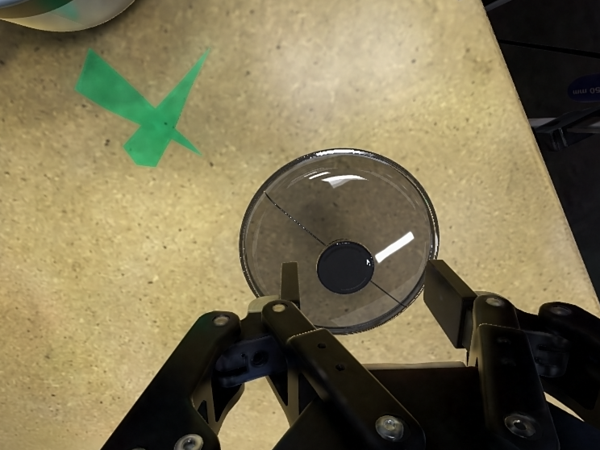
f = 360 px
the surface at <45, 270> depth from viewpoint:
23 centimetres
the surface at <462, 81> z distance from camera:
20 centimetres
more distant of the surface at <140, 399> / the surface at <410, 106>:
the surface at <410, 106>
depth to the surface at <543, 254>:
23 centimetres
point-to-point distance the surface at <462, 81>–the surface at <140, 399>:
21 centimetres
greater camera distance (the surface at <556, 158>, the surface at <447, 251>):
the surface at <556, 158>
the surface at <45, 270> distance from the surface at <556, 158>:
111 centimetres
the surface at <410, 106> to the surface at <543, 254> straight line:
13 centimetres
